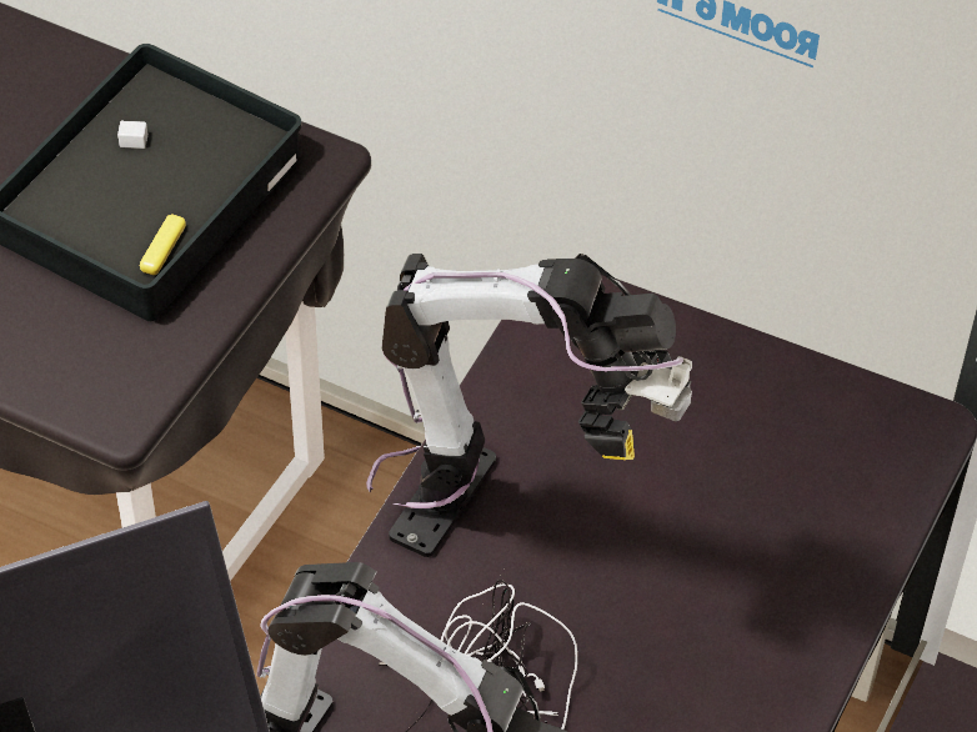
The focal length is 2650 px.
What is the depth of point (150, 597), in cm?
283.8
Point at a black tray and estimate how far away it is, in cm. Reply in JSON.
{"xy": [199, 148], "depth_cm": 403.7}
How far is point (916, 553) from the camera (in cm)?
371.4
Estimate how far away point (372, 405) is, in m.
4.70
